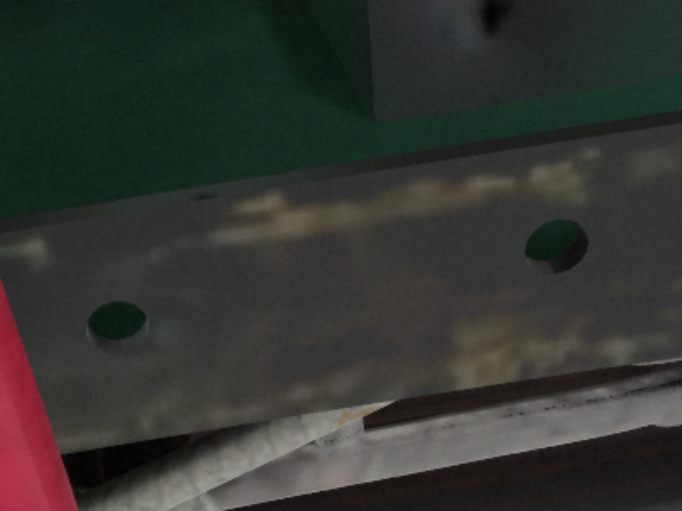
Query: What distance separates the point at (439, 281) from the camera? (in mm)
Result: 218
Query: how far is it the point at (677, 413) to the point at (510, 335)
(in mm)
Result: 197
Query: Less than 360 mm between the lens and the point at (510, 335)? Reply YES or NO.
Result: YES
